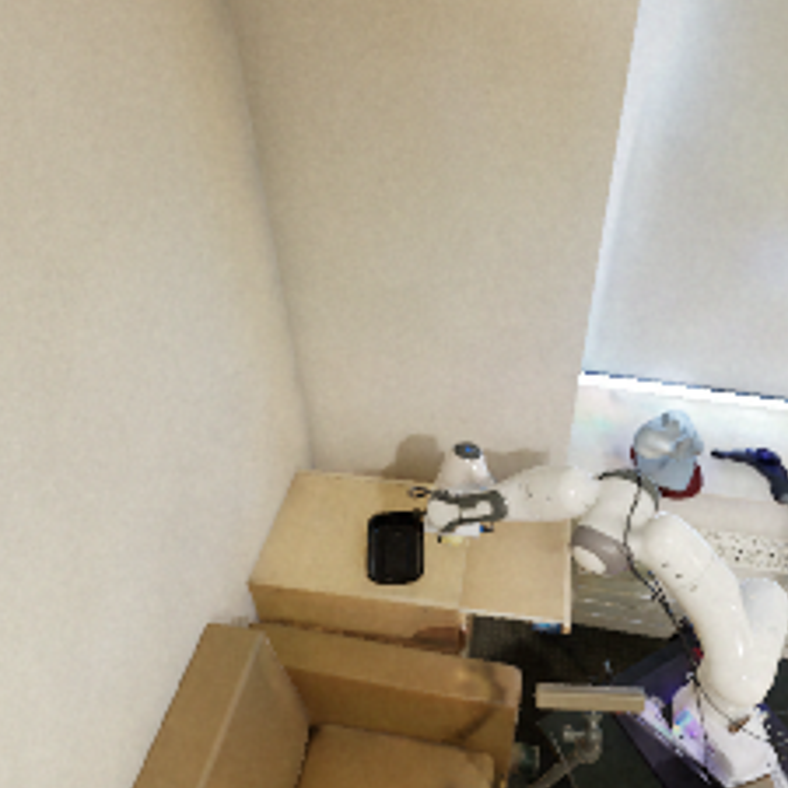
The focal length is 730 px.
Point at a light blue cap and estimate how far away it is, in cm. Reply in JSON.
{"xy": [674, 467], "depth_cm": 206.3}
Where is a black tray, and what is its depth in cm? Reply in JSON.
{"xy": [397, 558], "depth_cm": 196.3}
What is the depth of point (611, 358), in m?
2.352
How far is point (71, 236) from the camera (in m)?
1.073
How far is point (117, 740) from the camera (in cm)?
137.5
